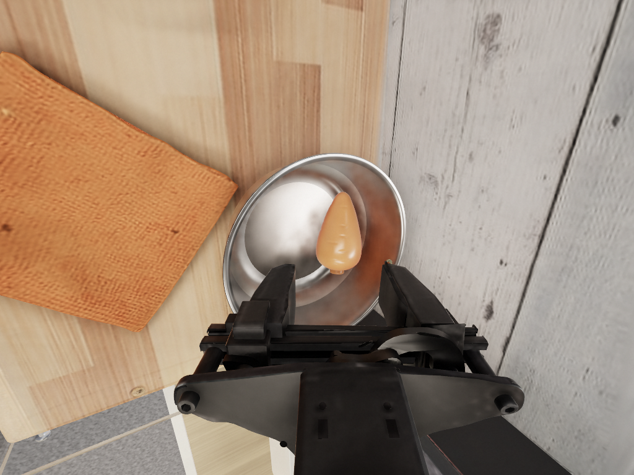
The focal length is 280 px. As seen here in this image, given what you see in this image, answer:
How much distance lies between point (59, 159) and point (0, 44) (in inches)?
1.80

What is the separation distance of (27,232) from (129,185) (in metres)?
0.045

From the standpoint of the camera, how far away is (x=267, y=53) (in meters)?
0.157

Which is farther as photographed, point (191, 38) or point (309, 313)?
point (309, 313)

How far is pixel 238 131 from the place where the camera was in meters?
0.163

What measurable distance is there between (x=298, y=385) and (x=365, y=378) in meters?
0.019

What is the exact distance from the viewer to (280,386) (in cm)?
8.0

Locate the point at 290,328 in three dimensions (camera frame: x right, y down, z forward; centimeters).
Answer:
(-1.0, 3.3, 10.4)

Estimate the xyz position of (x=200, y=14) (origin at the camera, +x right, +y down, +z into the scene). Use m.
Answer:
(-0.057, -0.109, 0.137)

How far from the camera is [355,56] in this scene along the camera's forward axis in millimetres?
182

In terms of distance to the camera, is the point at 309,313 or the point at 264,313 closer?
the point at 264,313

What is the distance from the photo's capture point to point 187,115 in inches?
5.84

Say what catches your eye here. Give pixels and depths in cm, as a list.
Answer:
- orange carrot [347,244]: 18.7 cm

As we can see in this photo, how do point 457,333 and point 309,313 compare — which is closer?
point 457,333

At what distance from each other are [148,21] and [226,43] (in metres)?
0.035

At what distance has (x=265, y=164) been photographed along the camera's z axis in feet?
0.580

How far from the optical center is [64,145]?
0.399 ft

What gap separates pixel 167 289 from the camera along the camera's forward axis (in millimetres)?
166
